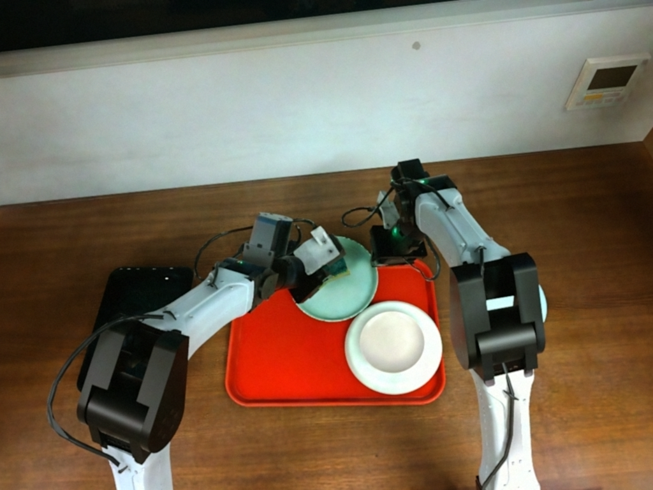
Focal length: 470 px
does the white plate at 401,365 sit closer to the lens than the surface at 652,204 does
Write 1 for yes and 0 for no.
1
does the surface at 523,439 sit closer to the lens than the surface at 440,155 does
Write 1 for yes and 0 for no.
1
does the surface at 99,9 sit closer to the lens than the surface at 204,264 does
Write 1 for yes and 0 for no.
1
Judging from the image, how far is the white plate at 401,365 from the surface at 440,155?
534 millimetres
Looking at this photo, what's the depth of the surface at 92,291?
1030 millimetres
